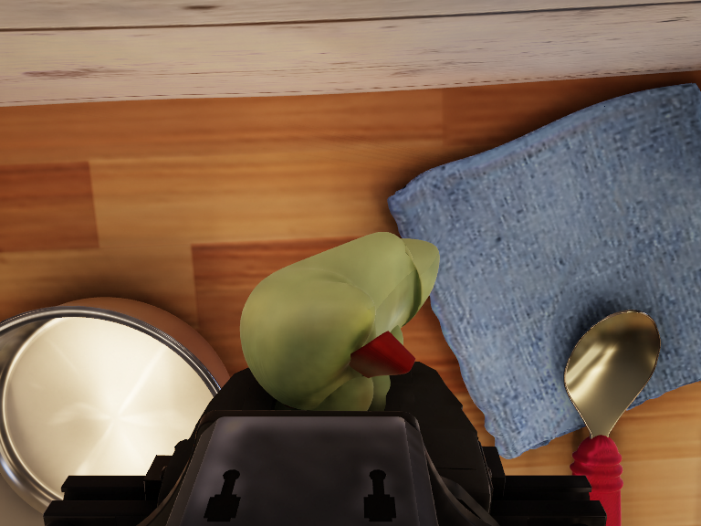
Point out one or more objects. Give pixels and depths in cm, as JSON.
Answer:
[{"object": "green plush toy", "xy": [327, 343], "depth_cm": 10.1}, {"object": "spoon", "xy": [627, 340], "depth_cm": 20.6}]

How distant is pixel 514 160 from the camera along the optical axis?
0.196 meters

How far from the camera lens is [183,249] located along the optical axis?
206mm

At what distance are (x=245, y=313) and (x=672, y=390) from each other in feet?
0.578

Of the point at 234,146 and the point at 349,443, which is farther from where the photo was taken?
the point at 234,146

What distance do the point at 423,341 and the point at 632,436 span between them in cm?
8.8

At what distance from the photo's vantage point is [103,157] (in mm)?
199

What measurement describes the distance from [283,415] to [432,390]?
5.6 cm

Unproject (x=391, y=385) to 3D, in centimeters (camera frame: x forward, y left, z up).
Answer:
(12.9, -0.9, -2.6)

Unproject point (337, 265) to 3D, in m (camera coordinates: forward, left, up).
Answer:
(0.129, 0.003, 0.000)

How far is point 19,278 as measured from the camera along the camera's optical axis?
206mm

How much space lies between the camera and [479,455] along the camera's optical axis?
104 millimetres

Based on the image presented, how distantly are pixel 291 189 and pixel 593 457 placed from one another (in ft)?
0.456

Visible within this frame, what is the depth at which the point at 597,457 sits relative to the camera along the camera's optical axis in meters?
0.210

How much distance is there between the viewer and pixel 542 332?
0.683ft

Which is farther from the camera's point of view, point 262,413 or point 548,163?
point 548,163

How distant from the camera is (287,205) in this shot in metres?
0.204
